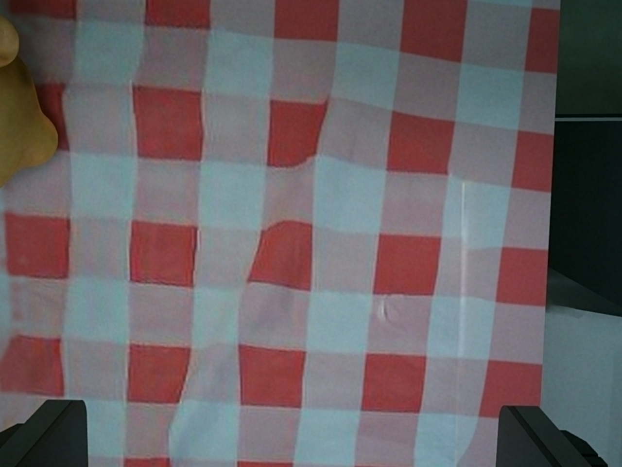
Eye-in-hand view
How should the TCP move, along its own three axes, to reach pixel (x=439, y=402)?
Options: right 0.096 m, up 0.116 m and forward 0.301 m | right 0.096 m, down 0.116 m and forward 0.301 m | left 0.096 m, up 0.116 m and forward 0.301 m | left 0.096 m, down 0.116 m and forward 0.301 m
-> right 0.096 m, down 0.116 m and forward 0.301 m
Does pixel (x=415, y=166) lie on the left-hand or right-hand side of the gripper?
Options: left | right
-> right
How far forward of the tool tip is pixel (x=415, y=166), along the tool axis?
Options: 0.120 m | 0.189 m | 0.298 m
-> 0.298 m
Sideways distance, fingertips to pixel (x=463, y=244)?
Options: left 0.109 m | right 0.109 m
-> right 0.109 m
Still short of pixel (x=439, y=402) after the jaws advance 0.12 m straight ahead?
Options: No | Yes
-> Yes
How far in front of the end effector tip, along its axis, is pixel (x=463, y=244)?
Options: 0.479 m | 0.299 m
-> 0.299 m
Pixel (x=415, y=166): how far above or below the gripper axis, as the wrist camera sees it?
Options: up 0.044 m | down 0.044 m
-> up 0.044 m
